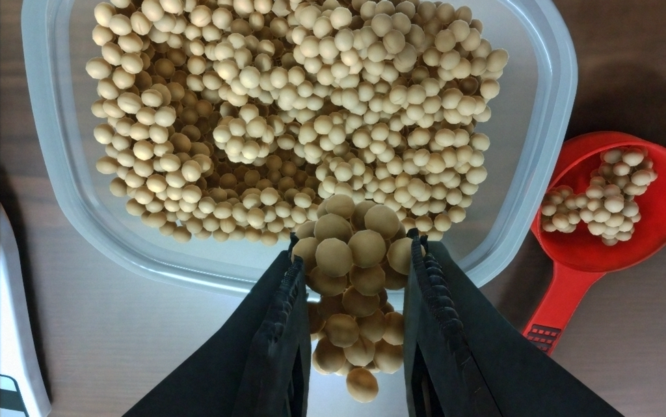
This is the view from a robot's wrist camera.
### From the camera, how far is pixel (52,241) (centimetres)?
24.3 cm

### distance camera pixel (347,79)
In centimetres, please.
15.0 cm

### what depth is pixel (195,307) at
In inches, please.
10.3 in

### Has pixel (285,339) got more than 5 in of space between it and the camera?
no

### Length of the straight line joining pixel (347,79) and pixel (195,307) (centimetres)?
17.7 cm

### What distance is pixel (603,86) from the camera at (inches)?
7.6 in

